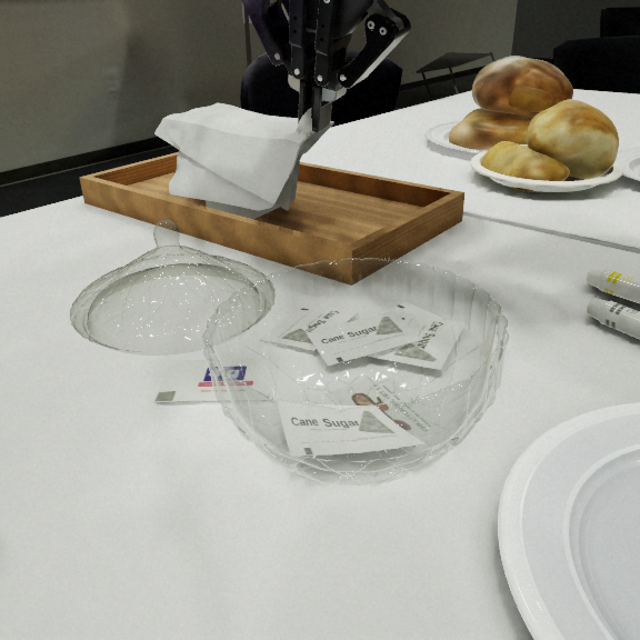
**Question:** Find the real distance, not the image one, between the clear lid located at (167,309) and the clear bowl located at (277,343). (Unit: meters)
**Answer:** Approx. 0.078 m.

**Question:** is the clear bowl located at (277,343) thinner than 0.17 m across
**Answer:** Yes.

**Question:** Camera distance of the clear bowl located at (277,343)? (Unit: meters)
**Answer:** Approx. 0.312 m.

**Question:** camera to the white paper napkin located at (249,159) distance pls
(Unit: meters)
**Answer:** Approx. 0.506 m.

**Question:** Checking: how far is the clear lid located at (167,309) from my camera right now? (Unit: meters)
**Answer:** Approx. 0.352 m.

